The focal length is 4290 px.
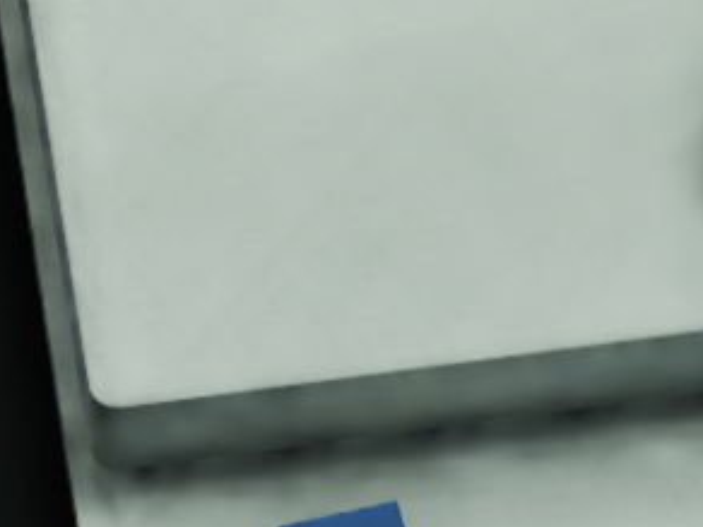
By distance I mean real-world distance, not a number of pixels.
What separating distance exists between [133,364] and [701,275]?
2.32 inches

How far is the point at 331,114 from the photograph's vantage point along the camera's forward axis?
447mm

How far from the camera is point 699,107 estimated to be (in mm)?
449

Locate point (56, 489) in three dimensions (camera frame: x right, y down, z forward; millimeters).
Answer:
(-31, 23, 446)

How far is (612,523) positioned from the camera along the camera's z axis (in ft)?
1.443

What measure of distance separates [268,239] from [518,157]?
2.8 centimetres

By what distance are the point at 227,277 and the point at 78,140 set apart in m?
0.022

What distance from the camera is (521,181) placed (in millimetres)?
444

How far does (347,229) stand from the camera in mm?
440

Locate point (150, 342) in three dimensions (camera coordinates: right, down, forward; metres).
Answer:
(-0.020, 0.008, 0.432)

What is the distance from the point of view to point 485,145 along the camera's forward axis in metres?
0.446

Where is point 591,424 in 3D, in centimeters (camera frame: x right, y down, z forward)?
(2.5, 1.7, 44.5)

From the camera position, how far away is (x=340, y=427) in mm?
441

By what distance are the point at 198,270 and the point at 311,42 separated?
0.099 feet

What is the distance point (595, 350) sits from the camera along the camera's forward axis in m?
0.435

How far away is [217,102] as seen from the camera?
447 mm

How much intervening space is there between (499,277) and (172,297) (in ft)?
0.110
